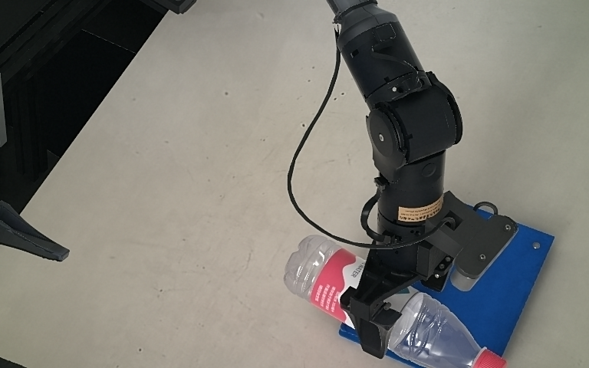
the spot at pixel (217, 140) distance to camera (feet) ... 6.0
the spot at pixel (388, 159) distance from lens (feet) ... 4.9
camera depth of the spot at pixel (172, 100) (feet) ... 6.1
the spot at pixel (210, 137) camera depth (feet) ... 6.0
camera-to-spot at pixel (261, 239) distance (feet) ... 5.8
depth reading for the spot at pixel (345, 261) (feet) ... 5.5
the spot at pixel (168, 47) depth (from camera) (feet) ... 6.2
